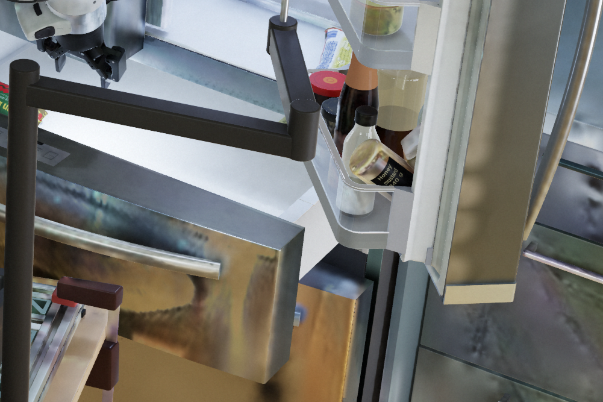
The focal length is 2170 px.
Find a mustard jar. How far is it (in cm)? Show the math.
Pixel: (390, 173)
Edges: (370, 184), (394, 152)
Size in pixels = √((394 - 370)² + (184 - 152)²) = 40 px
Actual size ≈ 5.4 cm
Distance from the camera = focal length × actual size / size in pixels = 2170 × 5.4 / 40 = 292.9 cm
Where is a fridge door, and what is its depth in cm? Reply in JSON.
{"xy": [477, 33], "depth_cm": 277.9}
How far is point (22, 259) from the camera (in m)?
2.535
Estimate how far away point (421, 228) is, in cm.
293.6
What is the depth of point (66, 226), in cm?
314.2
